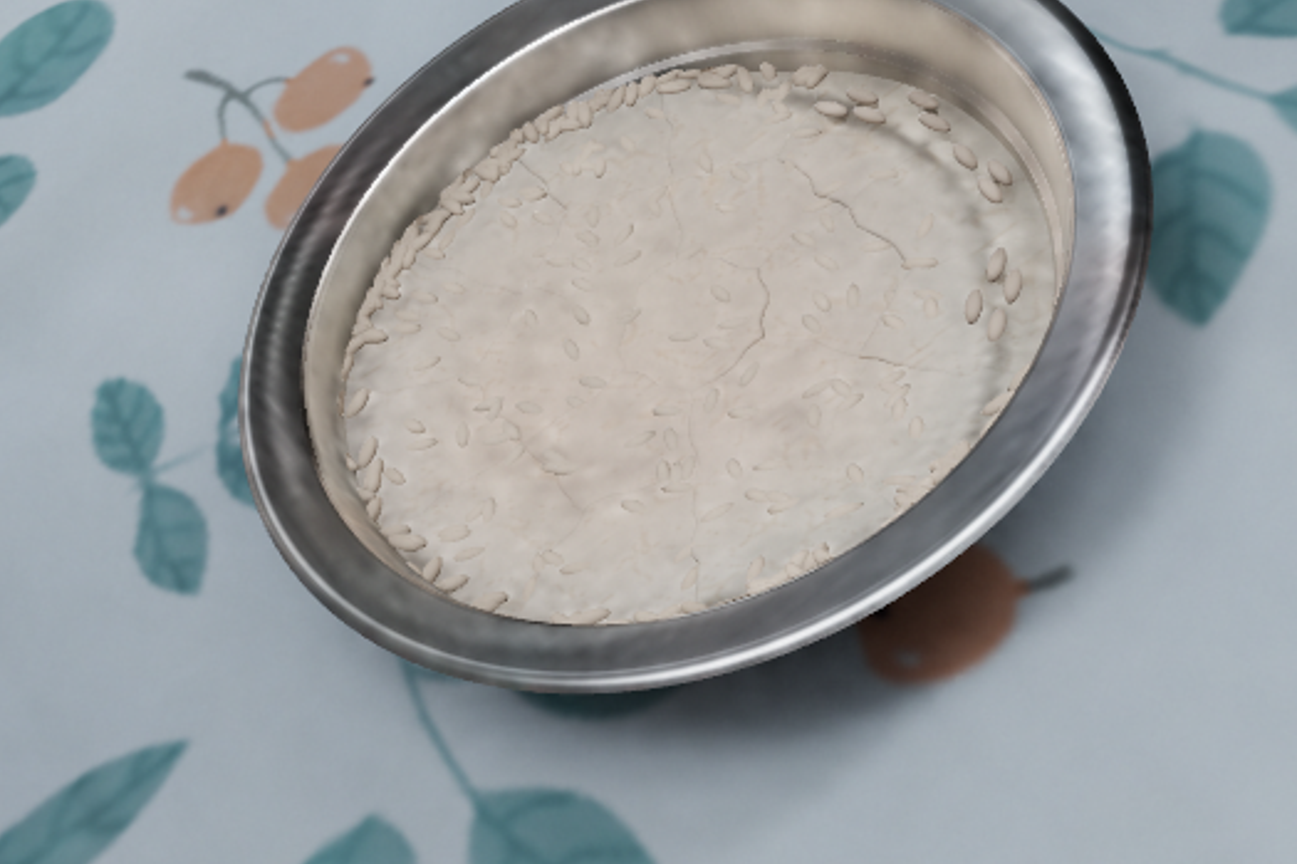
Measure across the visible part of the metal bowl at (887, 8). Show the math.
Real size ≈ 13.5 cm
Edge pixels: (262, 522), (1128, 89)
Size in the image = √((1128 - 262)² + (522 - 89)²) = 968 px
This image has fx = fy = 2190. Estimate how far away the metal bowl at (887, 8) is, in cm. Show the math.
Distance = focal length × real size / size in the image = 2190 × 13.5 / 968 = 30.5 cm
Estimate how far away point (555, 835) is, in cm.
31.3
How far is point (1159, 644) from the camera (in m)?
0.291
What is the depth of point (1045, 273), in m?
0.304
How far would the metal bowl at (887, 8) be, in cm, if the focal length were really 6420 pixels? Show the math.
Distance = focal length × real size / size in the image = 6420 × 13.5 / 968 = 89.5 cm
